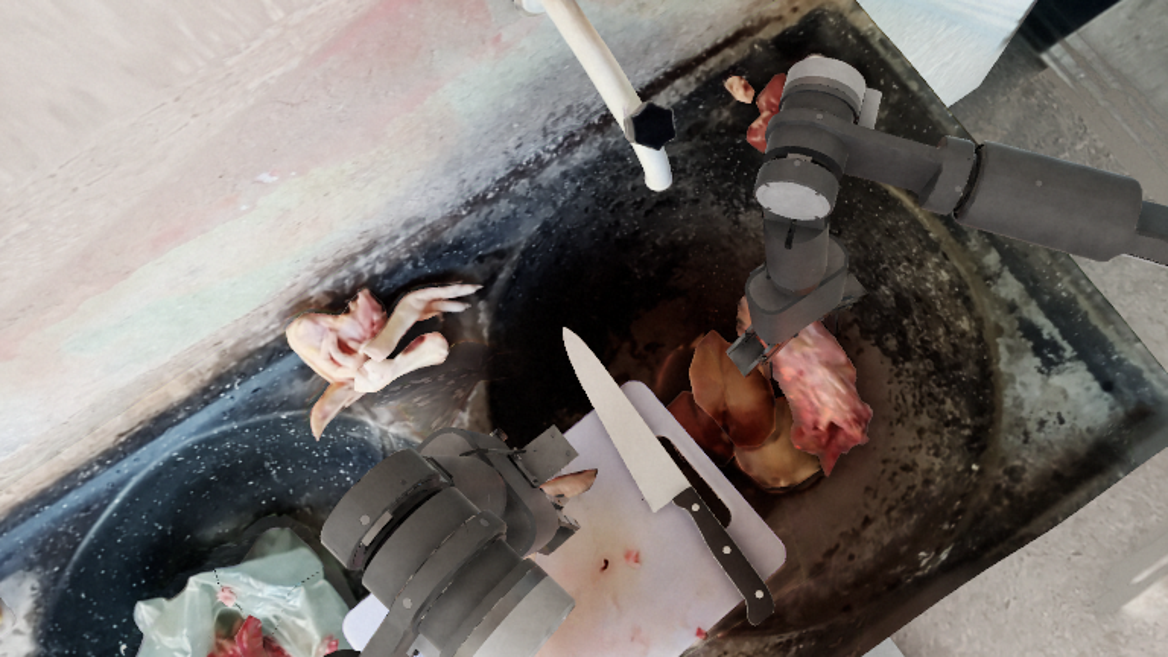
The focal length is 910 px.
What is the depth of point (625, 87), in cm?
59.4
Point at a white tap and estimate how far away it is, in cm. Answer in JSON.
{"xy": [592, 50], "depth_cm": 60.0}
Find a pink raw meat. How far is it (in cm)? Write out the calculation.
Location: (831, 426)
Edges: (792, 417), (856, 375)
Apparent size = √((856 − 792)² + (417 − 375)²) = 77 px
True size ≈ 7.6 cm
Distance from the camera = focal length × true size / apparent size = 910 × 7.6 / 77 = 89.8 cm
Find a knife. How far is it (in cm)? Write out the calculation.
Location: (616, 409)
Edges: (640, 491), (676, 464)
Apparent size = √((676 − 640)² + (491 − 464)²) = 45 px
True size ≈ 3.9 cm
Distance from the camera = focal length × true size / apparent size = 910 × 3.9 / 45 = 78.9 cm
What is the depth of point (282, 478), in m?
0.913
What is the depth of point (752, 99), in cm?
86.1
